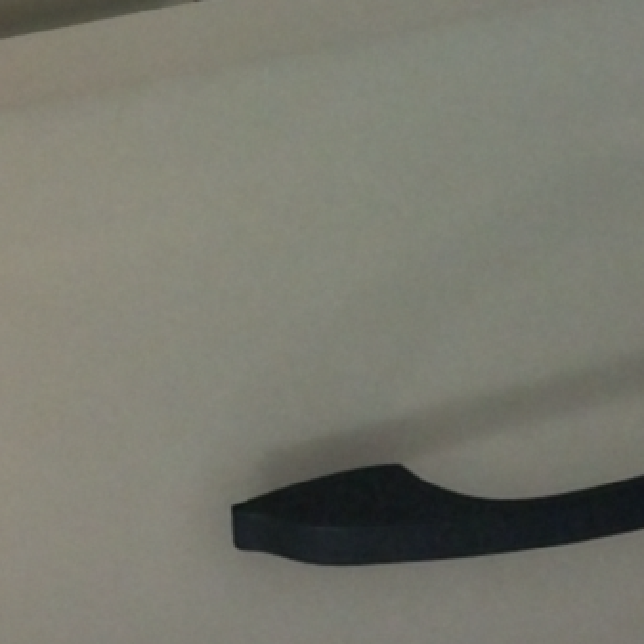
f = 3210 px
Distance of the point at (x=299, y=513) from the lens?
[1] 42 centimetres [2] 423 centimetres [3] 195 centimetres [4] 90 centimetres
1
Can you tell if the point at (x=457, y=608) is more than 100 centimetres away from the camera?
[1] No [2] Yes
1
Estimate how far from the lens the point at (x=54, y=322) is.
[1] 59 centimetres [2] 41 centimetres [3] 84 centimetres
2
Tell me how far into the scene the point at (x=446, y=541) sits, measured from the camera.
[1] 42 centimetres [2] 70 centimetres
1
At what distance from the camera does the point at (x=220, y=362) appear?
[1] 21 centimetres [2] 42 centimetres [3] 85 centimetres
2
